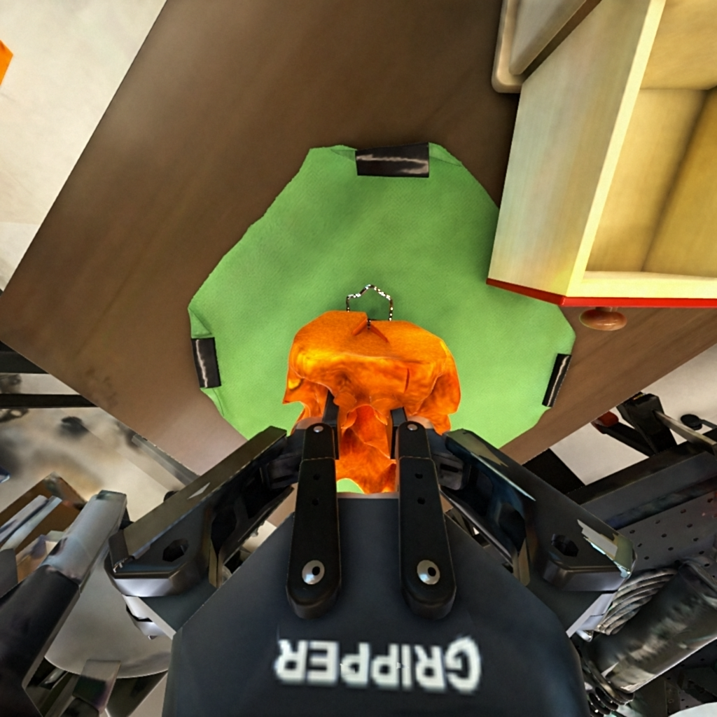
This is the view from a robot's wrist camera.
### Along the viewing direction, how far away is the surface at 648,186? Report lengths in centimetres.
18.1

### Quick one: the surface at 190,150 nearer the lens than the surface at 685,694?
yes

### Distance from camera to the surface at 603,197: does it exceed 6 cm?
yes

